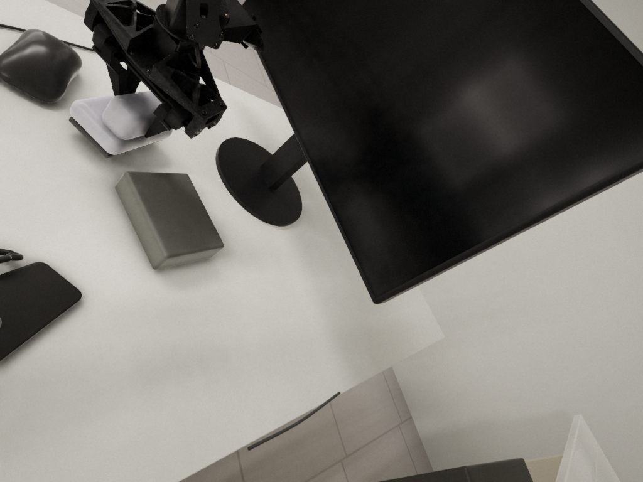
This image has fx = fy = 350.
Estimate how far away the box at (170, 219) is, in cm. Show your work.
Physical size ≈ 12.5 cm
Opposite edges: (148, 172), (190, 262)
Size in the image = √((190 - 148)² + (262 - 172)²) = 99 px
Distance from the camera = focal length · physical size / size in the image = 350 · 12.5 / 99 = 44.2 cm
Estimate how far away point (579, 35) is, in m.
0.347
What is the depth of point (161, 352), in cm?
36.7
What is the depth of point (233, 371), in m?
0.419
